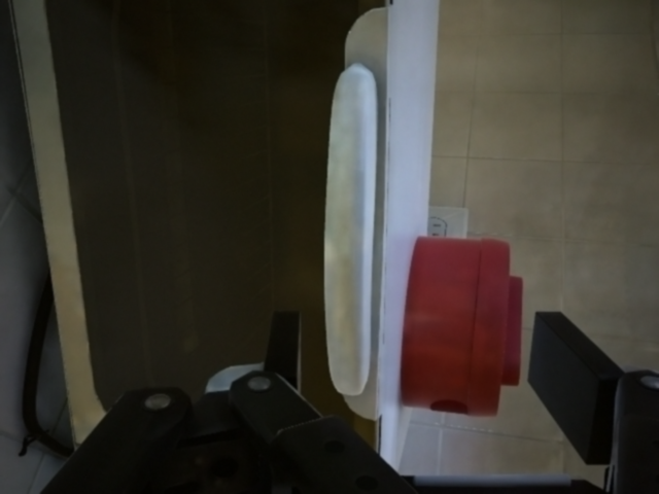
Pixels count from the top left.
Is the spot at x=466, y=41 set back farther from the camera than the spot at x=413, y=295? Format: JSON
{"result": true}
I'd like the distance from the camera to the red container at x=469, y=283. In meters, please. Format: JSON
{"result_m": 0.369}
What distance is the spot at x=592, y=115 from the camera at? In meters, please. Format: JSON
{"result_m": 0.757}
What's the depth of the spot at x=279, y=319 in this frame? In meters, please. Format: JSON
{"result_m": 0.155}
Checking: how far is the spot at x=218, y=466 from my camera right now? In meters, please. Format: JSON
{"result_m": 0.112}
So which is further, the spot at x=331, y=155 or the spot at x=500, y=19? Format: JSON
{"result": "spot at x=500, y=19"}
